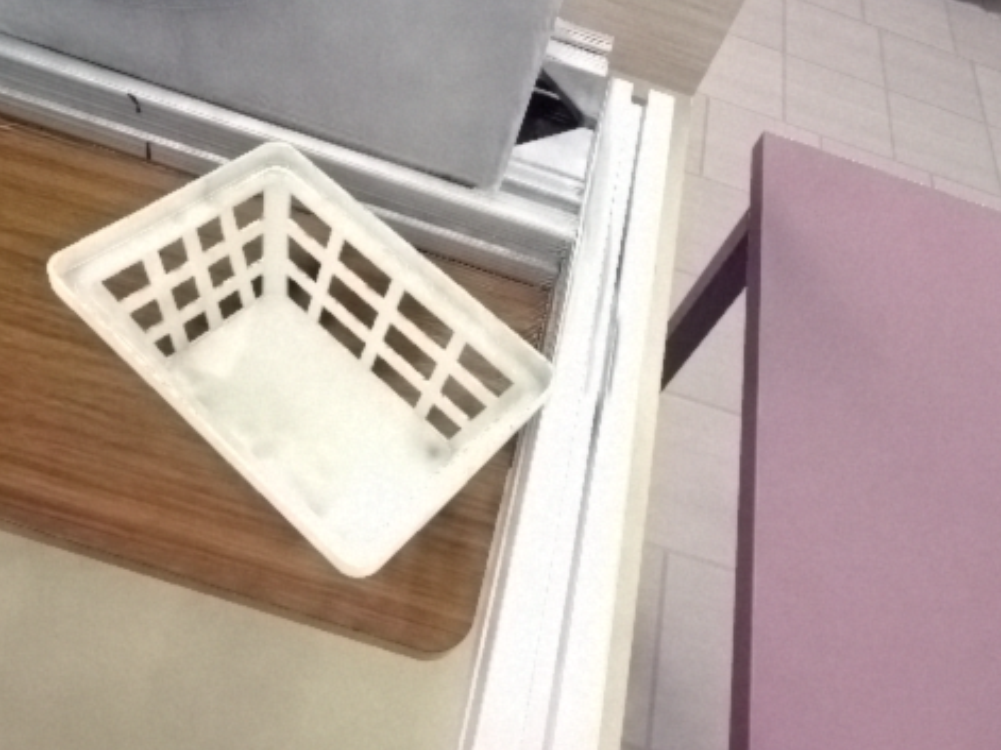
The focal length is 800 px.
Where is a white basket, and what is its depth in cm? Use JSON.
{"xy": [268, 406], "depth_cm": 31.7}
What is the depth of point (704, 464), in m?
1.398
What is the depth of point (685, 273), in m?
1.640
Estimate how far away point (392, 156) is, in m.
0.350
